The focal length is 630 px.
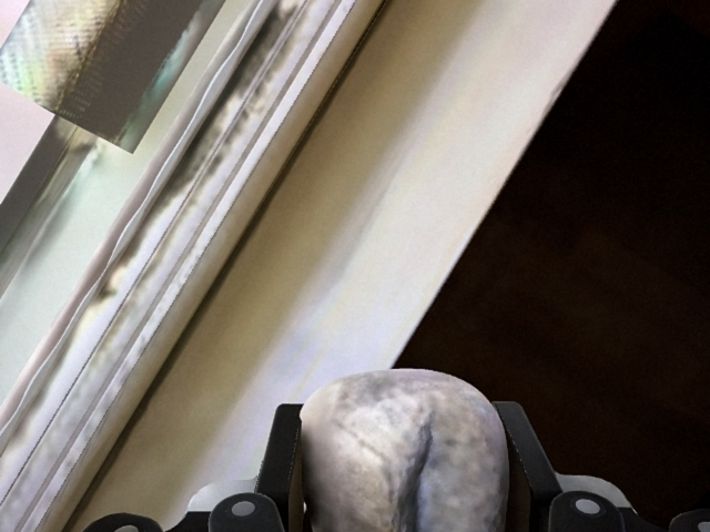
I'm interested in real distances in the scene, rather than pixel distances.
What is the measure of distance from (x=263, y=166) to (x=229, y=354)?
0.272 ft

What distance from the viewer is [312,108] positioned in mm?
258

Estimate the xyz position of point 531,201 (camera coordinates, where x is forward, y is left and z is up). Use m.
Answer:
(0.950, -0.266, 0.098)

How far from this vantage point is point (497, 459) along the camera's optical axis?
0.13 metres

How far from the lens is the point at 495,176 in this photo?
267 mm

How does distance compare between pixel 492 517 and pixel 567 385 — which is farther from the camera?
pixel 567 385

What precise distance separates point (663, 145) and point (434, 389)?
3.132 feet

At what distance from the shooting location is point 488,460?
13.1 centimetres

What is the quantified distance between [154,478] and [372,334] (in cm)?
11.0

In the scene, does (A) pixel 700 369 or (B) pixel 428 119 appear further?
(A) pixel 700 369

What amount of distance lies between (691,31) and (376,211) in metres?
0.85

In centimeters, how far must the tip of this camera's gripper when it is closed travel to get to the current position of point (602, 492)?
5.2

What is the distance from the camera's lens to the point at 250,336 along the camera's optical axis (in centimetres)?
26.6

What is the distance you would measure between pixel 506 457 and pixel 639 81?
964mm

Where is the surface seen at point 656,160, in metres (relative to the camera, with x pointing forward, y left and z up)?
(0.950, -0.454, 0.160)

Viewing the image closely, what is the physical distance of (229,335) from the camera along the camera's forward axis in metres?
0.27

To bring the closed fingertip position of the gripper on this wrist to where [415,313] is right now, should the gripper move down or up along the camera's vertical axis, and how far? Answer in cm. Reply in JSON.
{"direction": "up", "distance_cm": 2.2}

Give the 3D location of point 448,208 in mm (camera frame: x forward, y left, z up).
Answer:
(267, -40, 24)

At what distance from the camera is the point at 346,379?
14.1 cm

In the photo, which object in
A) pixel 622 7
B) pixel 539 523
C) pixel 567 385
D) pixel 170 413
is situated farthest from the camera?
pixel 567 385

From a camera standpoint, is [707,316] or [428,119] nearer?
[428,119]

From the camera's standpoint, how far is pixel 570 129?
0.95 metres

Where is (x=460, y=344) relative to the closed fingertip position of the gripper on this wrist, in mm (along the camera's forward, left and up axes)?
(791, -149, -76)

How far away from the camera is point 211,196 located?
219 millimetres

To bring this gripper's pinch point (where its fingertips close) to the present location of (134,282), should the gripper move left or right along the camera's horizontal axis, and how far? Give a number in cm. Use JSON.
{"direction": "left", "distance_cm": 8.6}

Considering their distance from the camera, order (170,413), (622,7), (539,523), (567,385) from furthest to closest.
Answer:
(567,385), (622,7), (170,413), (539,523)

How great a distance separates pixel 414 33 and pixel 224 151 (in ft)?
0.34
